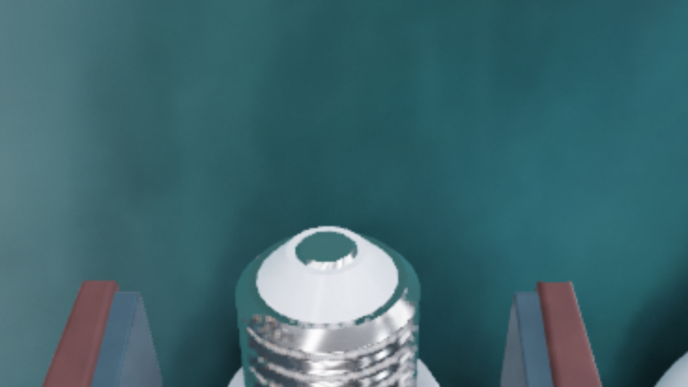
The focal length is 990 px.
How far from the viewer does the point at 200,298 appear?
16.7 centimetres

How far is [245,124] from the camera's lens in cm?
15.0

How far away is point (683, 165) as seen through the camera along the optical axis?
0.586 feet

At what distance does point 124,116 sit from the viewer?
144mm

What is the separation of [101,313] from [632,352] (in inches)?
4.93

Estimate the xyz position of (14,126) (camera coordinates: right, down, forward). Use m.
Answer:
(-0.046, -0.009, 0.141)

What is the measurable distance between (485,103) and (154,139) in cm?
5.3

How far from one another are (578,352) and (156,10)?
72mm

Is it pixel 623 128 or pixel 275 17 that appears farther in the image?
pixel 623 128

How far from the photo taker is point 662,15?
15.9 cm

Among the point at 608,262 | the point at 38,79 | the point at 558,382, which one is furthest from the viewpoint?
the point at 608,262

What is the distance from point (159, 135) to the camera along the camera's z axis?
148 millimetres

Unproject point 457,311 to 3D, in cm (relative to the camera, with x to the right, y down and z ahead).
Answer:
(2.1, 2.2, 18.4)

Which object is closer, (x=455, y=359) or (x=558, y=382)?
(x=558, y=382)

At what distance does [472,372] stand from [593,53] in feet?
0.230

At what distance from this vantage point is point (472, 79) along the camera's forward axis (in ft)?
0.513

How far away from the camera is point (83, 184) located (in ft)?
0.488

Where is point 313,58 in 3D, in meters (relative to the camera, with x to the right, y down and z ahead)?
(-0.005, -0.020, 0.147)

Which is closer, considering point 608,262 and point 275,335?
point 275,335

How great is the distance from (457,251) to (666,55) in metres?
0.049

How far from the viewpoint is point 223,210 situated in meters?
0.158

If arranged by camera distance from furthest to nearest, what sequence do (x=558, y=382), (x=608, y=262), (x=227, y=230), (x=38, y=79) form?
(x=608, y=262) > (x=227, y=230) > (x=38, y=79) > (x=558, y=382)
